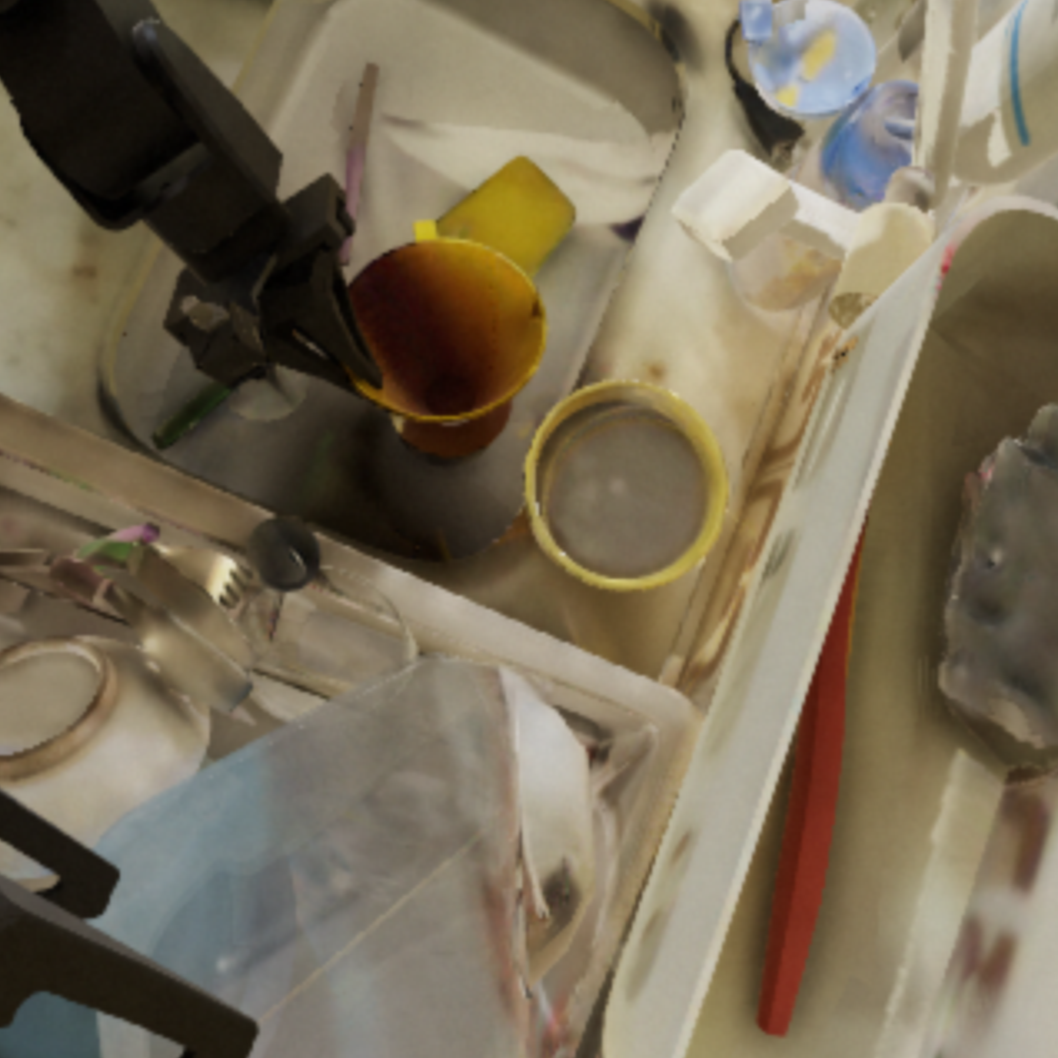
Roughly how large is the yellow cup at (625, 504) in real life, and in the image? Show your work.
Physical span: about 11.8 cm
Opposite edges: (625, 380), (625, 592)
Span in the image = 592 - 380 = 212 px
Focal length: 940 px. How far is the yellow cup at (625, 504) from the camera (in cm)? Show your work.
Distance = focal length * physical span / span in the image = 940 * 11.8 / 212 = 52.3 cm
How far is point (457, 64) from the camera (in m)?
0.727
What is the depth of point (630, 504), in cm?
53.4
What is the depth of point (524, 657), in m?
0.474
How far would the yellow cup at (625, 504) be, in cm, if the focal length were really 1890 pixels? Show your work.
Distance = focal length * physical span / span in the image = 1890 * 11.8 / 212 = 105.2 cm
